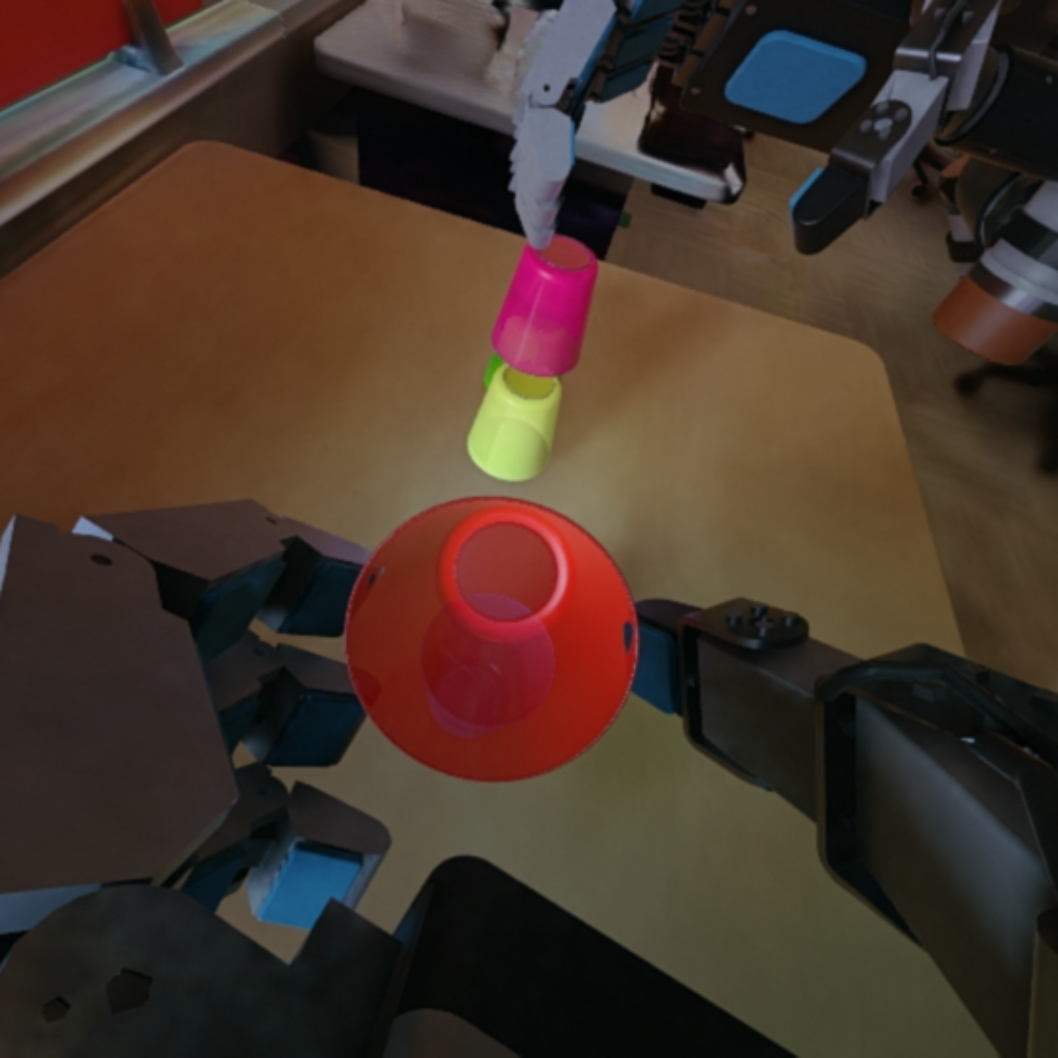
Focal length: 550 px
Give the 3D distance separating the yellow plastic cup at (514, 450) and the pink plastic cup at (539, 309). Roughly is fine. They're about 11 centimetres apart.
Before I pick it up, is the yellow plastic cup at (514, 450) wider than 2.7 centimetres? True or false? True.
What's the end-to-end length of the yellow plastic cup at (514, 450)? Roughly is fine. My estimate is 9 centimetres.
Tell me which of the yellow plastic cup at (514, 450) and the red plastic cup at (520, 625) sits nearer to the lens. The red plastic cup is the nearer one.
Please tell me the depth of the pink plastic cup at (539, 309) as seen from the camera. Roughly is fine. It's 41 centimetres away.
